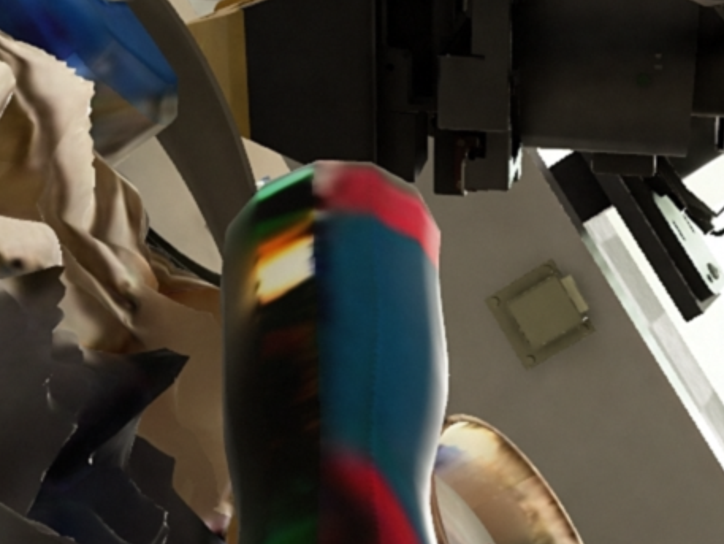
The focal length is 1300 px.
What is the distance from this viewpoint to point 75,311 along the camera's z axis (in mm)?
232

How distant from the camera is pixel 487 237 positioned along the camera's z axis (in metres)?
0.692

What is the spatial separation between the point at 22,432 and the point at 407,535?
0.063m

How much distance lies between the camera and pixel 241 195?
30.6 cm

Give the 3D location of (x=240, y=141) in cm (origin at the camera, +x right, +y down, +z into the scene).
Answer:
(-2.8, -3.0, 30.0)

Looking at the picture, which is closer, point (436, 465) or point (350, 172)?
point (350, 172)

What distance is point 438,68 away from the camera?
33.7 cm

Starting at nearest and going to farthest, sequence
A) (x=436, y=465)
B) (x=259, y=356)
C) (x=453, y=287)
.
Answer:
(x=259, y=356) → (x=436, y=465) → (x=453, y=287)

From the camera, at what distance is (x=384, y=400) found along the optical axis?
8.36 inches

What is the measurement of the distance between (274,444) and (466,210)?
1.625 feet

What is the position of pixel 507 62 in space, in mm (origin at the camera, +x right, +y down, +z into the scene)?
(36, -51, 318)

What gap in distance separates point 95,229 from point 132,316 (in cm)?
2.1

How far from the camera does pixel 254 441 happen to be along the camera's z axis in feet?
0.698

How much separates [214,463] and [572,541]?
0.546ft

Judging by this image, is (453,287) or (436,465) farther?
(453,287)

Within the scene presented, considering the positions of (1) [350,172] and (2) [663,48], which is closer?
(1) [350,172]

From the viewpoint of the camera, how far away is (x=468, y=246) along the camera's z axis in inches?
27.43

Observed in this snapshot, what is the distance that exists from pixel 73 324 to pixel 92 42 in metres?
0.088

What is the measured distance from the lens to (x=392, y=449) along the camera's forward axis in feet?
0.677

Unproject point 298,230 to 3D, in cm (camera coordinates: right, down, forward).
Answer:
(-1.2, -0.8, 24.3)

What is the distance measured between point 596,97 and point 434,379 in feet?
0.459

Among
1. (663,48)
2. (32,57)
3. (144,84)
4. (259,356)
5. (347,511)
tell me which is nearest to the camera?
(347,511)

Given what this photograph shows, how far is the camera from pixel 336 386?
21.2 centimetres
